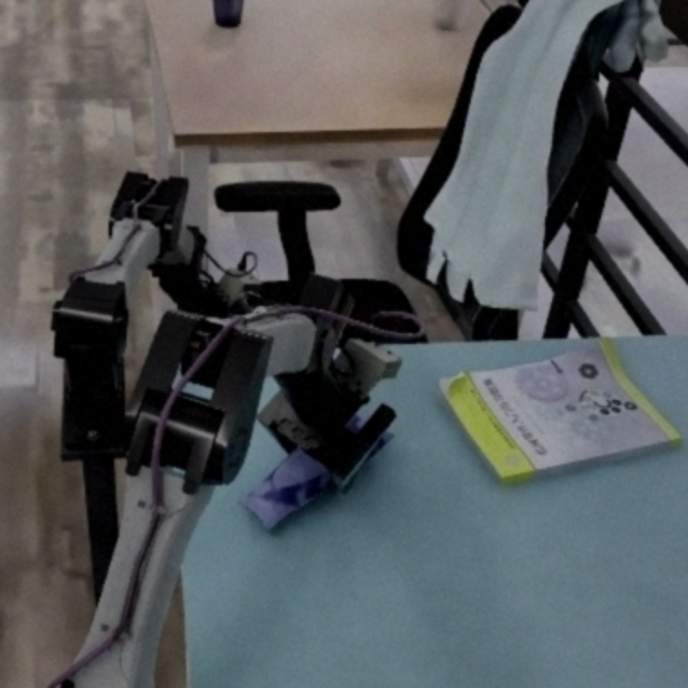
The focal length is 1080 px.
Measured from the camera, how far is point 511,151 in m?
1.762

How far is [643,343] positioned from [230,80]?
1.054 m

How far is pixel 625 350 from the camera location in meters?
1.586

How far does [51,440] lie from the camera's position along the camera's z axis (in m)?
2.417

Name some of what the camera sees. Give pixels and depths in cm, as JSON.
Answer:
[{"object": "tumbler", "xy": [229, 17], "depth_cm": 243.1}, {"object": "blue packet", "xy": [268, 502], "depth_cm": 123.2}, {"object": "white cloth", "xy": [507, 181], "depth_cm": 173.9}, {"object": "white paperback book", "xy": [542, 426], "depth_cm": 140.4}]

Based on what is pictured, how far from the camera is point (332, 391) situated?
1190mm

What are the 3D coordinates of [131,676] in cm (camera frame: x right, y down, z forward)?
(-16.9, 26.4, 83.4)

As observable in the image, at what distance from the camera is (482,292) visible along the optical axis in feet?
5.738

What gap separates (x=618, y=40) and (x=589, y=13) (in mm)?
92

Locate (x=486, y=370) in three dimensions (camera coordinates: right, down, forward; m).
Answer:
(0.196, 0.037, 1.518)

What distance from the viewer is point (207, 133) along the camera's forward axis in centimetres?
202.9

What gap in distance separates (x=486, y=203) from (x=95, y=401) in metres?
0.770

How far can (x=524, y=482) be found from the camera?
1.339 meters

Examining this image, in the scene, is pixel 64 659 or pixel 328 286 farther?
pixel 64 659

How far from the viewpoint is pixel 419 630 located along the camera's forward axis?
1.136 meters

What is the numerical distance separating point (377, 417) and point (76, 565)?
3.698ft

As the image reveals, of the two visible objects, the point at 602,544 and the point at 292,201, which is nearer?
the point at 602,544

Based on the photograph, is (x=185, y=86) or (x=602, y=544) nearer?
(x=602, y=544)
